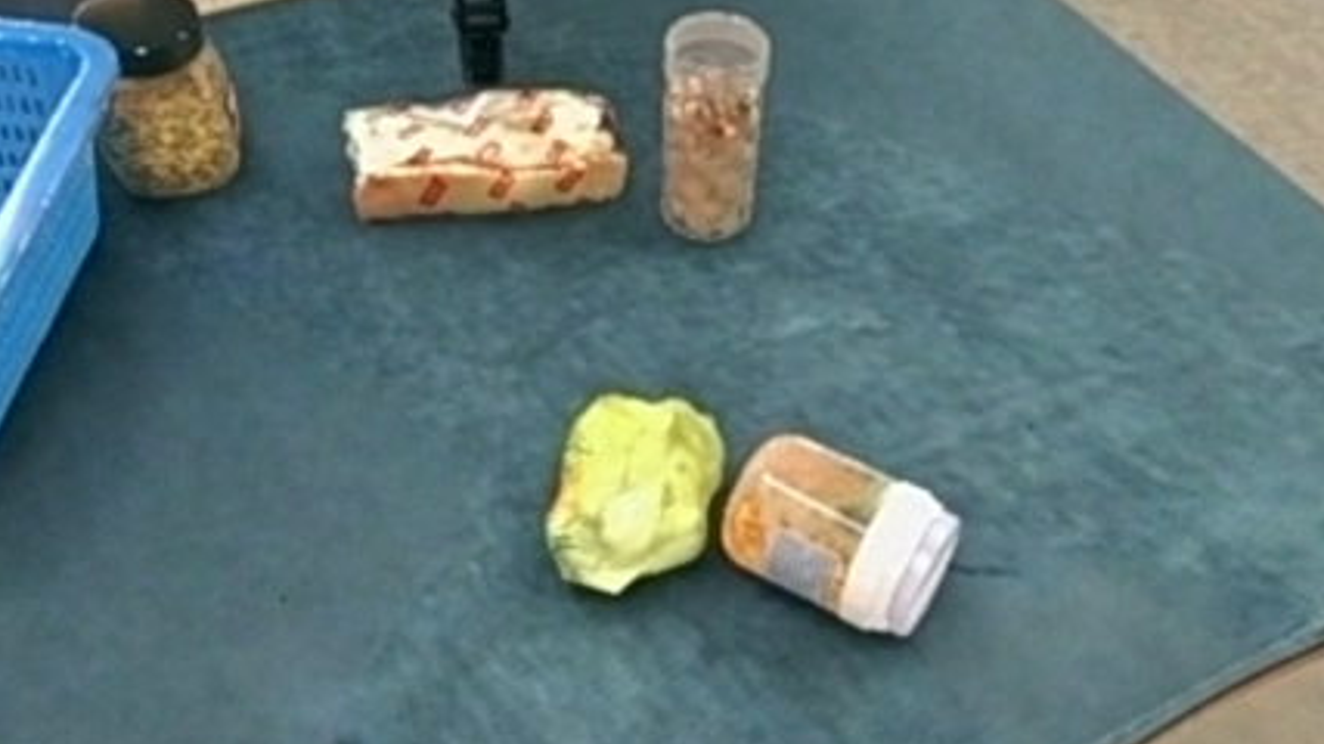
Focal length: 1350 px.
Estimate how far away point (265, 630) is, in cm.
60.4
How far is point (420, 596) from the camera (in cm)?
62.1
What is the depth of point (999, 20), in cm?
95.8
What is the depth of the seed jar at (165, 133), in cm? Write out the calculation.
Actual span ≈ 7.6 cm
Edge pixels: (108, 160), (235, 101)
Apparent span = √((235 − 108)² + (160 − 101)²) = 140 px
Distance = focal length × actual span / apparent span = 1350 × 7.6 / 140 = 73.3 cm
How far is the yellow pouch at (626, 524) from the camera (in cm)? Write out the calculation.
Actual span ≈ 9.3 cm
Edge pixels: (609, 591), (658, 403)
Apparent span = √((658 − 609)² + (591 − 403)²) = 194 px
Distance = focal length × actual span / apparent span = 1350 × 9.3 / 194 = 64.7 cm
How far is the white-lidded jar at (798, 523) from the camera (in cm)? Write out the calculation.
Actual span ≈ 6.4 cm
Edge pixels: (771, 579), (834, 453)
Apparent span = √((834 − 771)² + (579 − 453)²) = 141 px
Distance = focal length × actual span / apparent span = 1350 × 6.4 / 141 = 61.3 cm
